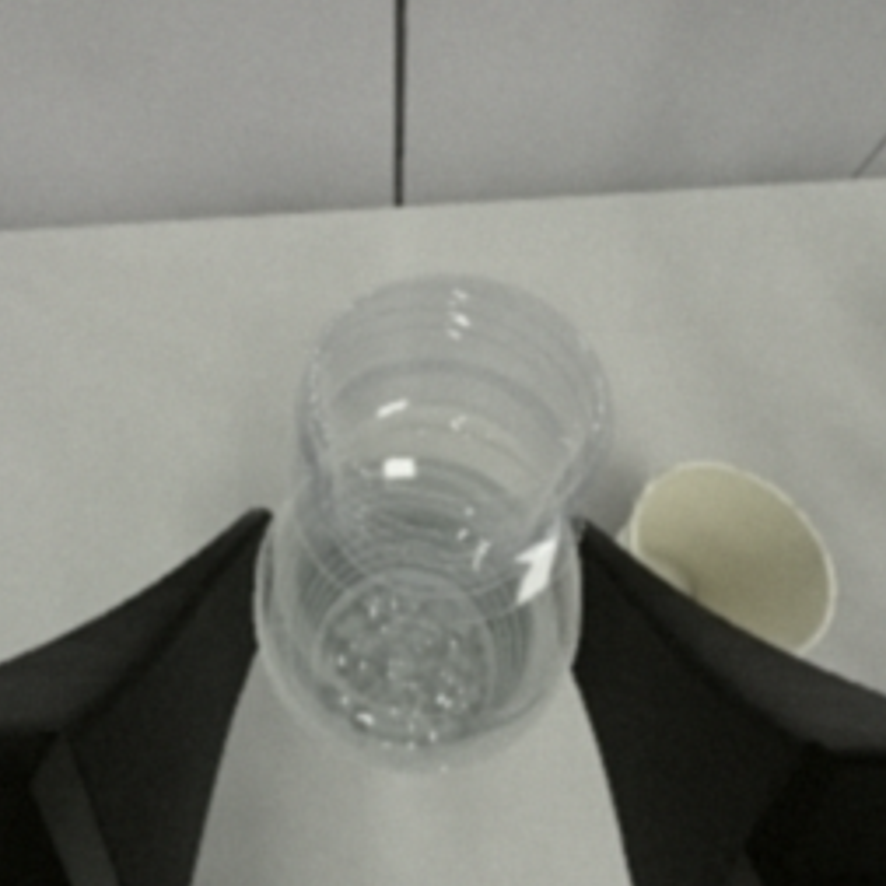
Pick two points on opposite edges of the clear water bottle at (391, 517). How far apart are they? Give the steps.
Physical span ≈ 3.2 cm
Edge pixels: (287, 499), (577, 550)
Span in pixels = √((577 - 287)² + (550 - 499)²) = 294 px
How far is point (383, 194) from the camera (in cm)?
42.7
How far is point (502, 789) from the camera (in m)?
0.23
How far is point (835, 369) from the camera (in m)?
0.35
